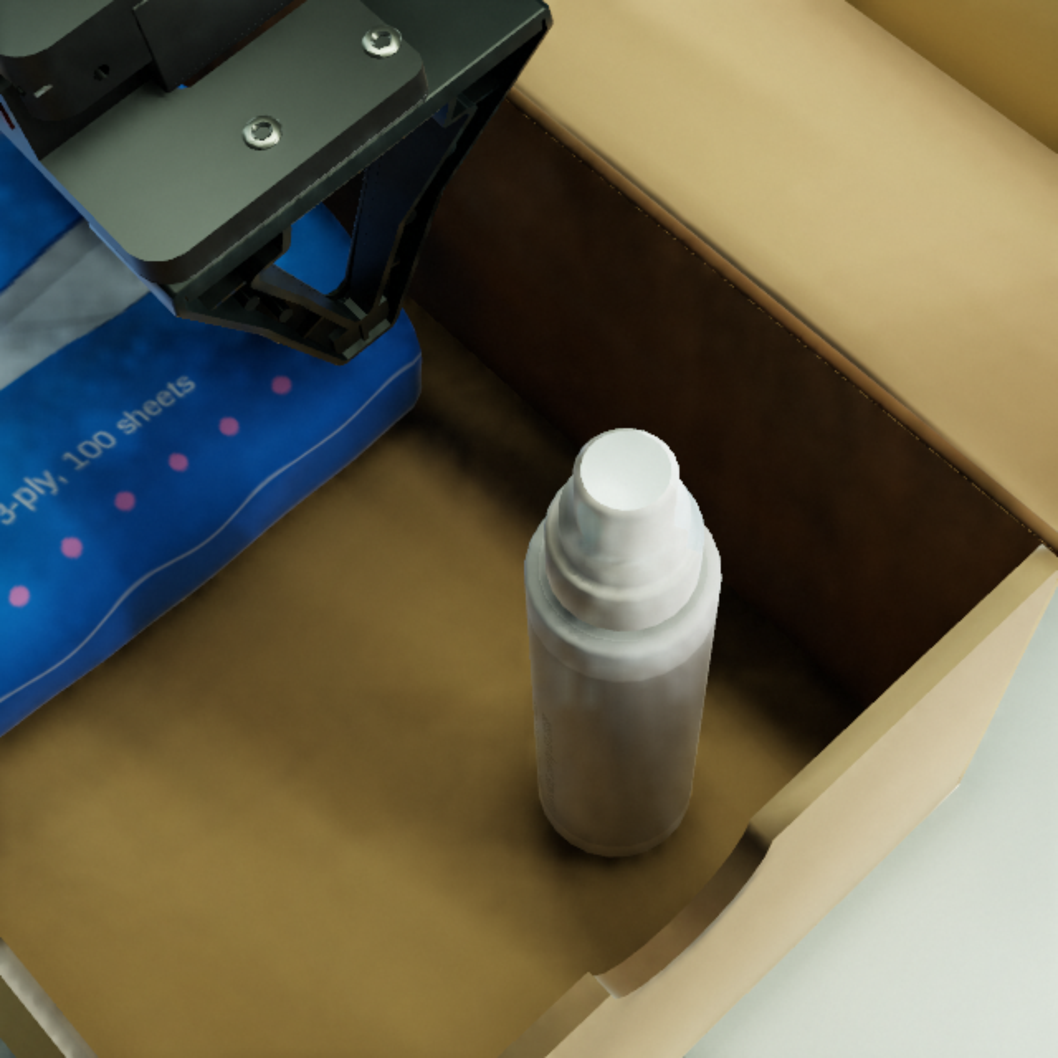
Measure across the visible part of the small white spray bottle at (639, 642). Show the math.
True span ≈ 2.6 cm
Endpoints: (529, 642), (712, 642)
Span in pixels = 712 - 529 = 183 px
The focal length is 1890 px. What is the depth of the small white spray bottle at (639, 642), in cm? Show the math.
Depth = focal length × true span / span in pixels = 1890 × 2.6 / 183 = 26.9 cm
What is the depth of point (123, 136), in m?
0.248
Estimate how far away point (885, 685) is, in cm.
33.2
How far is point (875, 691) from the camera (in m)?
0.337
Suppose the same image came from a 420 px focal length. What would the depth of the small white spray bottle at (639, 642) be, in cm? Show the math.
Depth = focal length × true span / span in pixels = 420 × 2.6 / 183 = 6.0 cm
